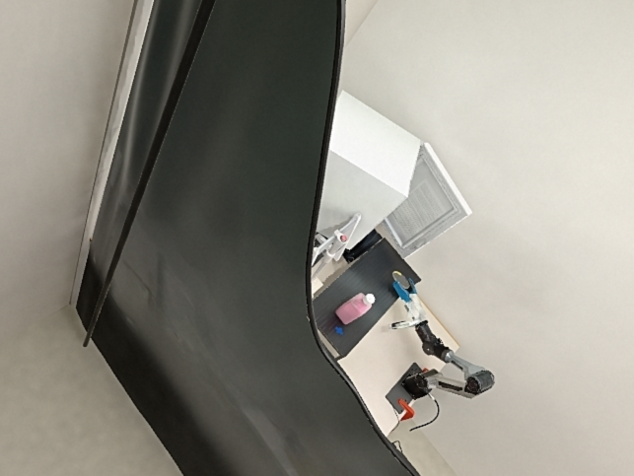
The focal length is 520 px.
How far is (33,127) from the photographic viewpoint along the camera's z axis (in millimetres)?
1187

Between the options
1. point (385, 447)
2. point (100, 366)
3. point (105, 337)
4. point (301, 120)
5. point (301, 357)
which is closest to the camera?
point (301, 120)

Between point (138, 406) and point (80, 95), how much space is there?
1669 mm

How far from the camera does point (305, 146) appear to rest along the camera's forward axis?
902 millimetres

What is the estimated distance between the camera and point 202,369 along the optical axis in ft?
5.44

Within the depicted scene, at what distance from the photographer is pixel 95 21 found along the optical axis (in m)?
1.04

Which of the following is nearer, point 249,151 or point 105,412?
point 249,151

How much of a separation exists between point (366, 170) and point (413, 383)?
96.9 cm

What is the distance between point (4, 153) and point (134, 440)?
1.67 meters

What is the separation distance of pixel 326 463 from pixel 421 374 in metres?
0.94

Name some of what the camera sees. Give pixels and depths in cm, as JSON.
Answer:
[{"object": "pink bottle", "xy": [364, 302], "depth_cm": 201.2}]

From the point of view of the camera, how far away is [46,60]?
40.95 inches

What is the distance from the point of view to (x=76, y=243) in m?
1.96

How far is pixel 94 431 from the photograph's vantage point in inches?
92.14

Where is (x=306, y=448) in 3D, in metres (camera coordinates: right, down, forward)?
(-0.030, 0.571, 1.408)

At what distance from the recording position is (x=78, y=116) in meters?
1.28

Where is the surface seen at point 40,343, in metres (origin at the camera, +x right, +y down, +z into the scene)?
(-1.293, 0.494, 2.397)

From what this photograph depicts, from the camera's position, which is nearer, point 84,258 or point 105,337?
point 84,258
